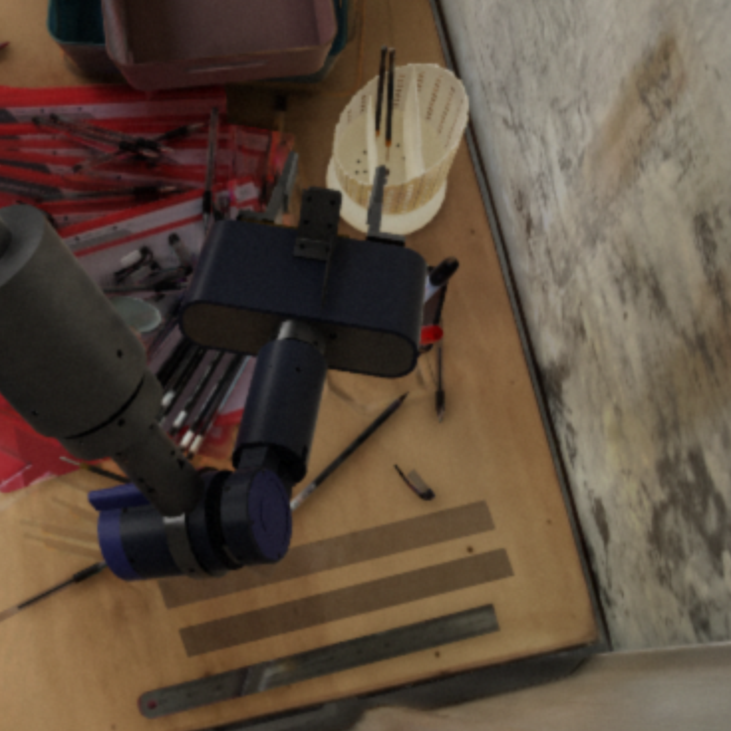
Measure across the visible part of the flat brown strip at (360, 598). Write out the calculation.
Physical size ≈ 30.2 cm
Edges: (182, 643), (510, 561)
Size in pixels = sqrt((510 - 182)^2 + (643 - 561)^2) = 338 px
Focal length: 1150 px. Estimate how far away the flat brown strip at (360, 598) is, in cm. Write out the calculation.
Distance from the camera = focal length * physical size / size in pixels = 1150 * 30.2 / 338 = 102.8 cm
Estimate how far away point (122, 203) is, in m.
1.108
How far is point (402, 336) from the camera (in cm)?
74.9
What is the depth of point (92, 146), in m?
1.123
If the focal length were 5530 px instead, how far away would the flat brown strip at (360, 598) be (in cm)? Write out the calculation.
Distance from the camera = focal length * physical size / size in pixels = 5530 * 30.2 / 338 = 494.1 cm
